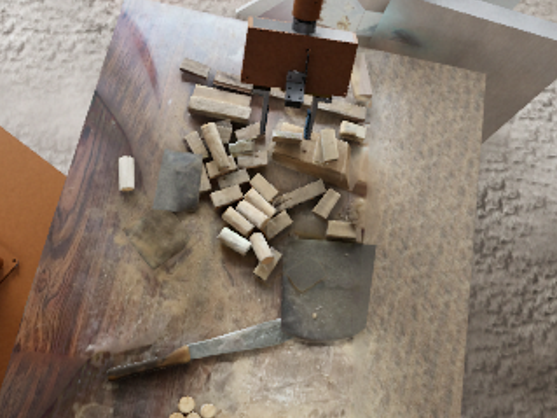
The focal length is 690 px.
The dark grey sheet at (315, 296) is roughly 5.5 inches across.
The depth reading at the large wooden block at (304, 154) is 43.9 inches.
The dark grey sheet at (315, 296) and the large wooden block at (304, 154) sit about 8.8 inches from each other.
